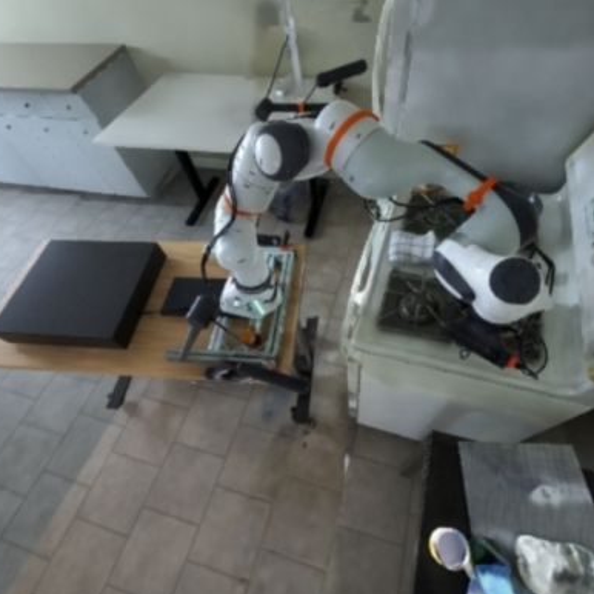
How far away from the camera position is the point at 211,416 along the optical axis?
5.845 feet

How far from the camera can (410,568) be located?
4.149 ft

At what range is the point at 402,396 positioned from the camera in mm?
1101

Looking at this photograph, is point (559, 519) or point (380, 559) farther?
point (380, 559)

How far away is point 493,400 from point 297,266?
0.832 metres

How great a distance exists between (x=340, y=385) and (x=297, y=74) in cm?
177.1

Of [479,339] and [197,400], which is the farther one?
[197,400]

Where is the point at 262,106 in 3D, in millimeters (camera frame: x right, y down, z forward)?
(-103, -611, 1118)

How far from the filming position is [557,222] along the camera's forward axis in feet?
3.418

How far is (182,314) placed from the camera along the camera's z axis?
1.226 metres

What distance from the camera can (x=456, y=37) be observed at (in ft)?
3.040

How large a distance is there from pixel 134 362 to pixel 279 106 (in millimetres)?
1000

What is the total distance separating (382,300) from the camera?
3.200 feet

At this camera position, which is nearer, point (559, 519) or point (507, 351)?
point (507, 351)

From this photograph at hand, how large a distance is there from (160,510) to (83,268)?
1160mm

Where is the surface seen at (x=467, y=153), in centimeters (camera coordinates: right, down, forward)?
(61.3, -50.8, 115.2)

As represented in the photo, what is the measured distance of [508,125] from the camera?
103.7 centimetres
